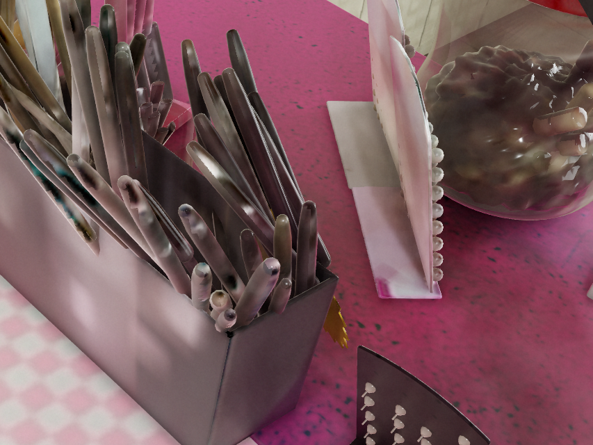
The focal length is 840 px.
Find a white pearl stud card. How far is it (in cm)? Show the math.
Location: (404, 235)
Edge pixels: (397, 40), (397, 298)
Size in the image = 298 - 40 = 258 px
Physical size: about 14.1 cm
Depth = focal length * physical size / size in the image = 840 * 14.1 / 258 = 45.9 cm
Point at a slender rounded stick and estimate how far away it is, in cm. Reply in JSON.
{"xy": [200, 290], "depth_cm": 28.0}
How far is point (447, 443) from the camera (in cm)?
32.7
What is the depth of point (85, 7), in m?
0.320
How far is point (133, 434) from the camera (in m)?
0.399
